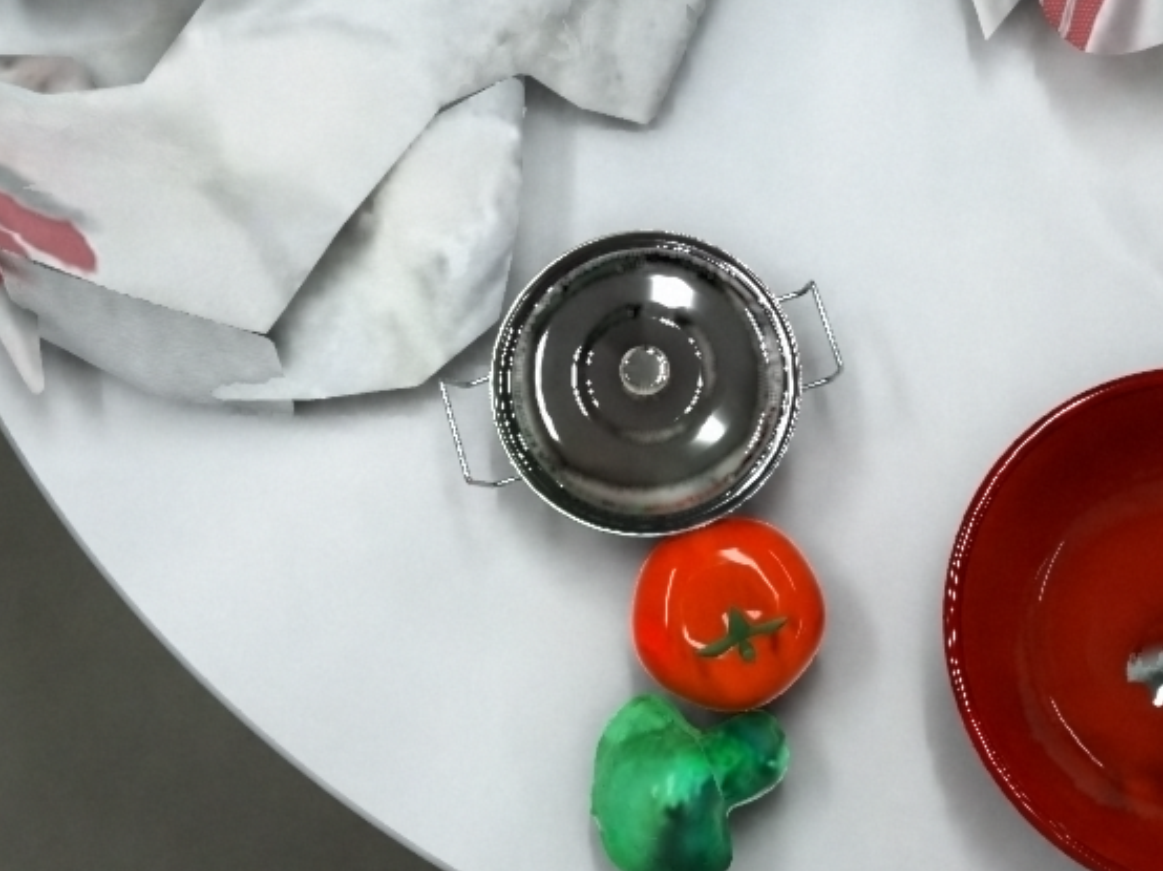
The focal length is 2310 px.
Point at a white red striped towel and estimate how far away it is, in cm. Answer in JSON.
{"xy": [292, 30], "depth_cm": 77.3}
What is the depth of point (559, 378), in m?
0.73
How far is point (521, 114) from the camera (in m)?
0.78
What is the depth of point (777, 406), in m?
0.73
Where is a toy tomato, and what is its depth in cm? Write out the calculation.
Pixel: (716, 618)
Edge pixels: (632, 614), (825, 614)
Apparent size = 825 - 632 = 193 px
Actual size ≈ 6.0 cm
Depth = focal length × actual size / apparent size = 2310 × 6.0 / 193 = 71.8 cm
